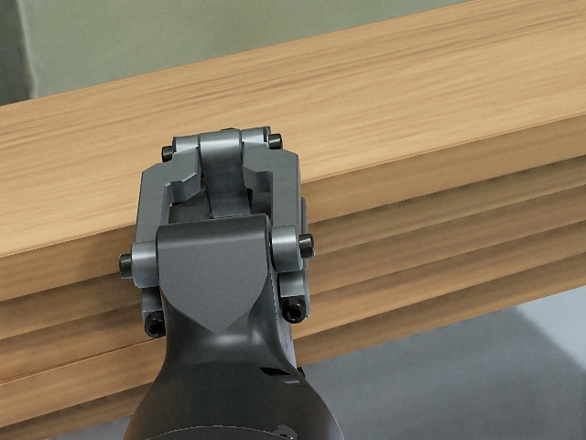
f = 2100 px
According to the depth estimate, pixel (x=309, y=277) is 54 cm from the camera.
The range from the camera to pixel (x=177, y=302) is 45 cm.
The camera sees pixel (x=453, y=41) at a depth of 62 cm.
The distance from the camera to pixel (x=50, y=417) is 53 cm.
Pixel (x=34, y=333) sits 52 cm from the camera.
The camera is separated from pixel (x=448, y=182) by 54 cm.
